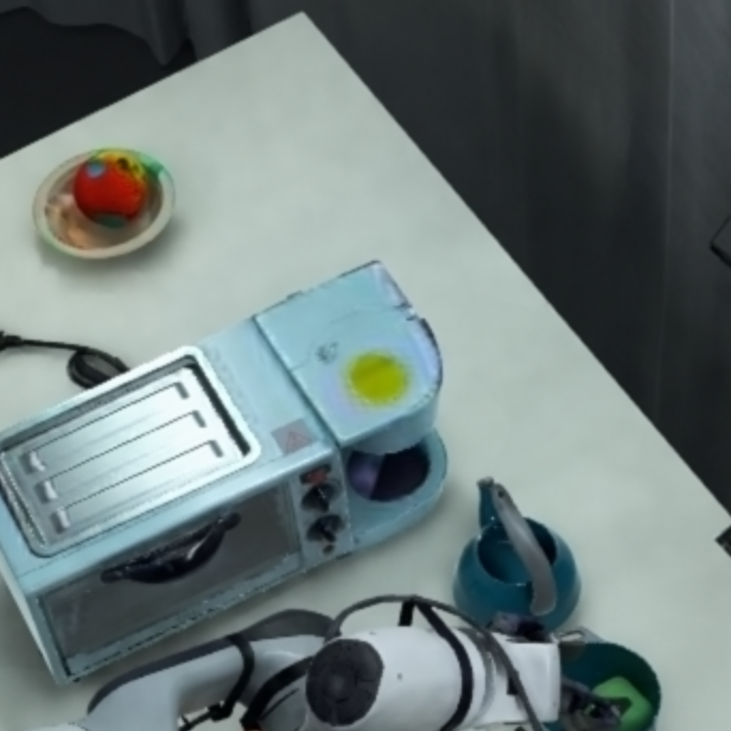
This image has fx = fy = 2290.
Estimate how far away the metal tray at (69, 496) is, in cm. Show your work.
True size ≈ 23.1 cm
Opposite edges: (4, 504), (230, 399)
Size in pixels = √((230 − 4)² + (504 − 399)²) = 249 px
Distance from the camera = focal length × true size / size in pixels = 2290 × 23.1 / 249 = 212.4 cm
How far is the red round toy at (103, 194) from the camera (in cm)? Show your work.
True size ≈ 8.2 cm
Opposite edges: (83, 215), (136, 162)
Size in pixels = √((136 − 83)² + (215 − 162)²) = 75 px
Distance from the camera = focal length × true size / size in pixels = 2290 × 8.2 / 75 = 250.4 cm
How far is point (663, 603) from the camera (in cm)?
220.9
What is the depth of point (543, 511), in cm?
228.1
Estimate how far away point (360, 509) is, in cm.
225.2
